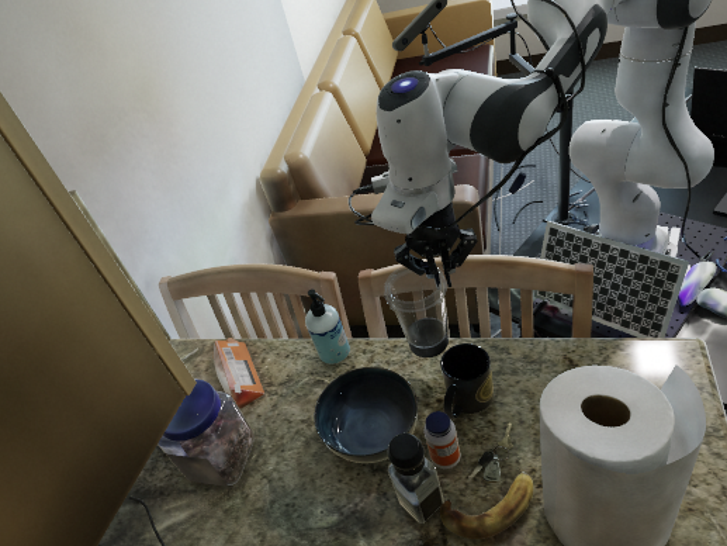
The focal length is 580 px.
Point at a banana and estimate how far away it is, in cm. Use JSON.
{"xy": [460, 522], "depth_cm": 87.0}
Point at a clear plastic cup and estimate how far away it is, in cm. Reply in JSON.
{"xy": [422, 296], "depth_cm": 105.0}
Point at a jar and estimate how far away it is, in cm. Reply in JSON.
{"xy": [208, 455], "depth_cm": 98.4}
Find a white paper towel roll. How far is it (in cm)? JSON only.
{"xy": [592, 481], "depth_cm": 65.6}
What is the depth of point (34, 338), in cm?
43.6
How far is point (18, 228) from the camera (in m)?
0.420
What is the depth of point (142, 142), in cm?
148.8
